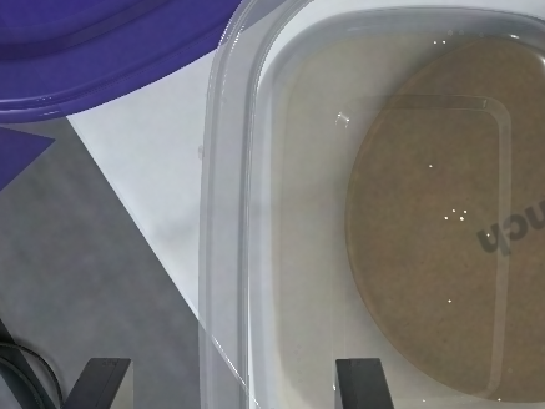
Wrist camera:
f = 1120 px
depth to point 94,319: 4 ft
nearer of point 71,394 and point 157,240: point 71,394
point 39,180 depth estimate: 4 ft
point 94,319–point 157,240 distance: 3 ft
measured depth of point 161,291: 4 ft
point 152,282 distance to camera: 4 ft
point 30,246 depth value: 4 ft
